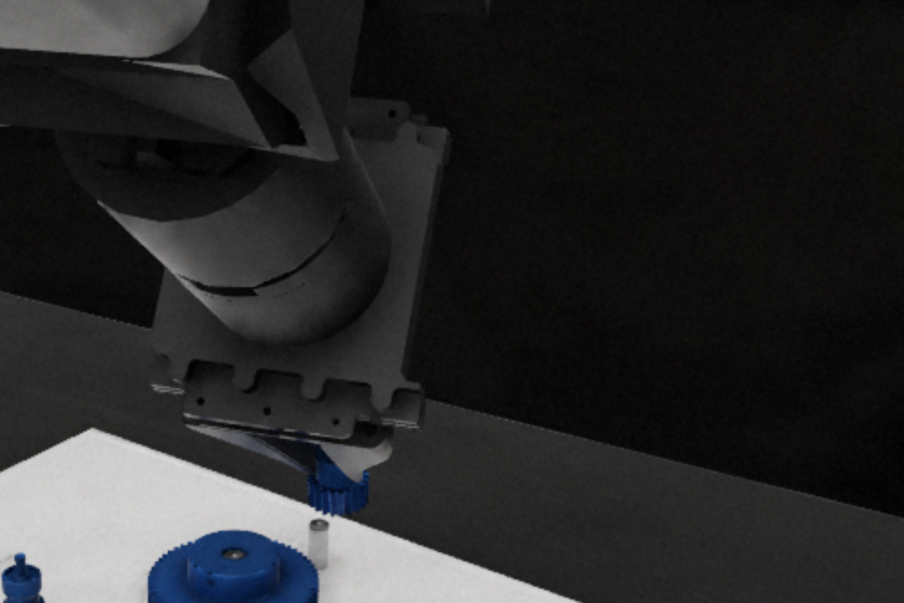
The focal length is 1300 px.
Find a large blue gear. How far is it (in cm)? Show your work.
Pixel: (248, 593)
Edges: (147, 589), (319, 589)
Span in pixels = 319 - 147 = 172 px
Real span ≈ 6.1 cm
Distance from the camera = focal length · real span / span in pixels = 1300 · 6.1 / 172 = 46.1 cm
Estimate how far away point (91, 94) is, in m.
0.227
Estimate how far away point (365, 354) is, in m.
0.361
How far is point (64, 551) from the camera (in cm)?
50.8
